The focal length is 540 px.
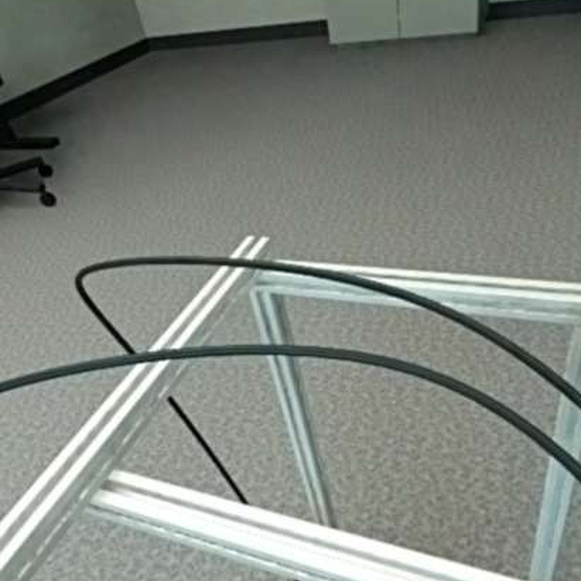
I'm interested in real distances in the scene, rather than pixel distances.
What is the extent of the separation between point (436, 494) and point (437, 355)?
342 mm

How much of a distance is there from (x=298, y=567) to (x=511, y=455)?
799 mm

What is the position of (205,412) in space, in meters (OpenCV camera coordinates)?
(-0.177, 0.260, 1.147)

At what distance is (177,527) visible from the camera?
262mm

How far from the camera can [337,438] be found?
1022 millimetres

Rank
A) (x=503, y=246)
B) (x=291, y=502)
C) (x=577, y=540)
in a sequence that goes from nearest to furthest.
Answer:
(x=577, y=540)
(x=291, y=502)
(x=503, y=246)

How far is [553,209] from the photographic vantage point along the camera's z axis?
154.4 centimetres

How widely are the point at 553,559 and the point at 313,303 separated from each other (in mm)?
936

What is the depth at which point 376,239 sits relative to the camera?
1.59 metres

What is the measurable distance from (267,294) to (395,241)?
1.17 m

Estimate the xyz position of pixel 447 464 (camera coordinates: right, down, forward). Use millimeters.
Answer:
(277, 308, 929)

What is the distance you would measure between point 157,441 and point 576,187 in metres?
1.39

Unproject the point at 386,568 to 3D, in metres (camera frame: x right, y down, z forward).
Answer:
(0.042, 0.122, 0.229)

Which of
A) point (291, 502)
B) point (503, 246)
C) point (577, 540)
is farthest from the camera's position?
point (503, 246)

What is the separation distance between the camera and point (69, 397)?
126.8 cm

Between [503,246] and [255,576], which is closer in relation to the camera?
[255,576]

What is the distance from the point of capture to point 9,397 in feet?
4.30

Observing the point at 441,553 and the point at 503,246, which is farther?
the point at 503,246

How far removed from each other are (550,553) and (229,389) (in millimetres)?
789

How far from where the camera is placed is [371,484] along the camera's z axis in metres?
0.93

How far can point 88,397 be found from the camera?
125.6 cm

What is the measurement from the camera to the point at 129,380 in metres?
0.32
